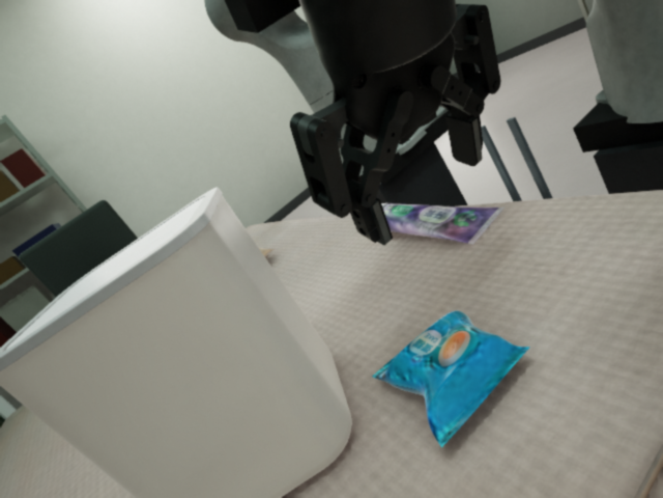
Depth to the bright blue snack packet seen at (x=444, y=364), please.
The picture puts the bright blue snack packet seen at (x=444, y=364) at a depth of 25.3 cm.

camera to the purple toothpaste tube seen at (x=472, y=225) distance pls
The purple toothpaste tube seen at (x=472, y=225) has a depth from the camera of 41.9 cm.

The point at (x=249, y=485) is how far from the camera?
The depth of the point at (x=249, y=485) is 26.3 cm.

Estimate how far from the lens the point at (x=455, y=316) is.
From where the picture was taken, the point at (x=455, y=316) is about 28.4 cm away.

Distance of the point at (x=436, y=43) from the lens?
The camera's distance to the point at (x=436, y=43) comes out to 21.9 cm.

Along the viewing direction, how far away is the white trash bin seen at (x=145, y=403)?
Along the camera's viewing axis, the white trash bin seen at (x=145, y=403) is 23.6 cm out.

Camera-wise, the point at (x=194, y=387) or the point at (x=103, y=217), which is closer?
In the comparison between the point at (x=194, y=387) and the point at (x=103, y=217), the closer to the camera is the point at (x=194, y=387).

